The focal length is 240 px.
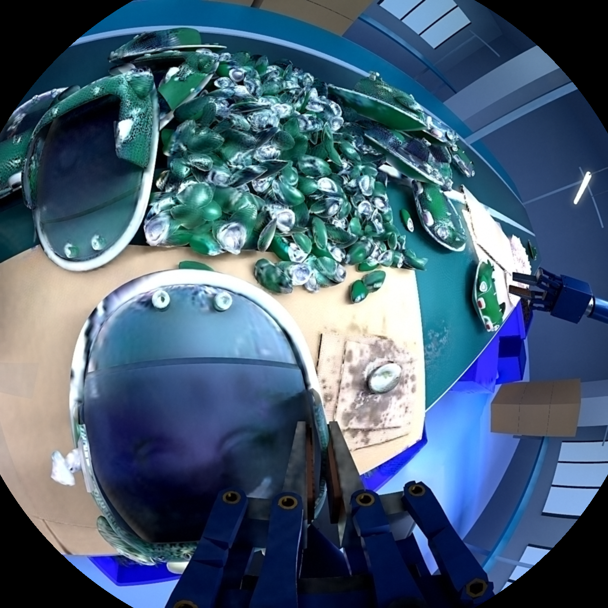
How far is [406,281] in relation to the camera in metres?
0.322

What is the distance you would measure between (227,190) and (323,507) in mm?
803

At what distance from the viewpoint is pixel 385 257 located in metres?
0.265

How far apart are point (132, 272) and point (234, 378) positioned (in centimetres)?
13.6

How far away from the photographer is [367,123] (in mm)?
286

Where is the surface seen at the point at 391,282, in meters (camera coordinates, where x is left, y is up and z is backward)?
(-0.116, 0.028, -0.305)

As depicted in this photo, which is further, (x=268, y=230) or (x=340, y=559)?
(x=340, y=559)

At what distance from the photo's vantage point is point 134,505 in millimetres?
72

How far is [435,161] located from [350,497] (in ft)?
1.735

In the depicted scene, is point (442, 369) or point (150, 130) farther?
point (442, 369)

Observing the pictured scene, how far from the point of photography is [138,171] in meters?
0.130

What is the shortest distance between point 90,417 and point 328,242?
24.8 cm

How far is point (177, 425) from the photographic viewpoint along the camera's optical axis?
0.096 m

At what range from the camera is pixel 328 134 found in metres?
0.216

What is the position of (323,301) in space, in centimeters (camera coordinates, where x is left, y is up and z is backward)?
(-2.0, 0.3, -24.8)

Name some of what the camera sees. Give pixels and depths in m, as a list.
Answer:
- stained cardboard square [326, 365]: 0.234 m
- green housing [72, 159]: 0.108 m

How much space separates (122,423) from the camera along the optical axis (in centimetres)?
8.2

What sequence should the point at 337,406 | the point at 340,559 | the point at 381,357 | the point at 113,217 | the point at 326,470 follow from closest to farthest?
the point at 326,470, the point at 113,217, the point at 337,406, the point at 381,357, the point at 340,559
